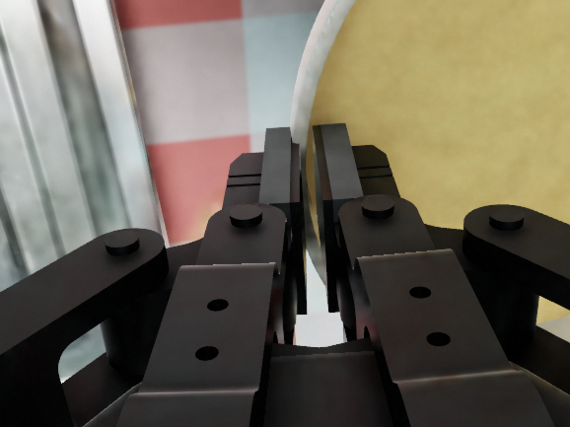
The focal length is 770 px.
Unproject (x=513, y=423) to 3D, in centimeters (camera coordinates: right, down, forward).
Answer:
(1.9, 1.8, 6.4)

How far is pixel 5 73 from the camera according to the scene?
250mm

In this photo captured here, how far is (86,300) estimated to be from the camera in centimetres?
10.0

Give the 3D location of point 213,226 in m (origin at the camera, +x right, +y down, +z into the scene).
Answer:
(-0.011, 0.002, 0.116)

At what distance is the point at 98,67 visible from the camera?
0.240m

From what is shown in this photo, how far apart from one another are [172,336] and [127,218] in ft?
0.609

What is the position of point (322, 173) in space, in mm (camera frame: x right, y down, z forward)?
(7, -7, 133)

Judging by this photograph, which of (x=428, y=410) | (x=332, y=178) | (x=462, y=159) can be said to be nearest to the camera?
(x=428, y=410)

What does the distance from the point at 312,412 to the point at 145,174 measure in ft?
0.618

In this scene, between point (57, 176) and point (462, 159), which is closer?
point (462, 159)

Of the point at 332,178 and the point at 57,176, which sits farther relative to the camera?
the point at 57,176

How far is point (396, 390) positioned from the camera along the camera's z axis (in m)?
0.071

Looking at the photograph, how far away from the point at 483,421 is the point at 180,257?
0.210 feet

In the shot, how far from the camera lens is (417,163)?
0.166m

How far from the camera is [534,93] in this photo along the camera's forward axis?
6.37 inches

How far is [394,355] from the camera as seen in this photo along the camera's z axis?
78 millimetres

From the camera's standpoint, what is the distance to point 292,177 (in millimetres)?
132

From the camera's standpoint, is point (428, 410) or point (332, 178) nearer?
point (428, 410)

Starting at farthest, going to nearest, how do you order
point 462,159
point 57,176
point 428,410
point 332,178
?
point 57,176 → point 462,159 → point 332,178 → point 428,410

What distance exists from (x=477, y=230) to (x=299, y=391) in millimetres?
41

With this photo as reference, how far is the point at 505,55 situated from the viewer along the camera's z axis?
0.157 metres

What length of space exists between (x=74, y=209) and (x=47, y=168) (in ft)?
0.058

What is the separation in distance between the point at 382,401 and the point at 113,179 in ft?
0.631
